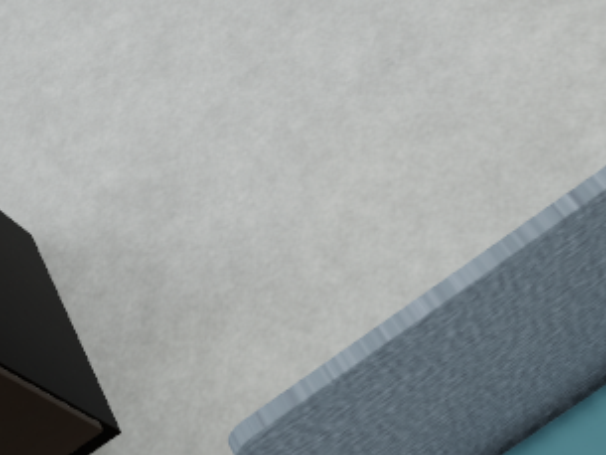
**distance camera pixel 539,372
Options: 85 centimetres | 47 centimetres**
47 centimetres

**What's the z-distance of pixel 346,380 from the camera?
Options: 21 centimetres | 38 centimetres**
38 centimetres

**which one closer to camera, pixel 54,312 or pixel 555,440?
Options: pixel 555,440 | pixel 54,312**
pixel 555,440

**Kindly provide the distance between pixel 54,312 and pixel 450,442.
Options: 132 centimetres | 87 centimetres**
132 centimetres

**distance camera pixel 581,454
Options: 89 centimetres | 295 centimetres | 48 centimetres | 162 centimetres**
48 centimetres

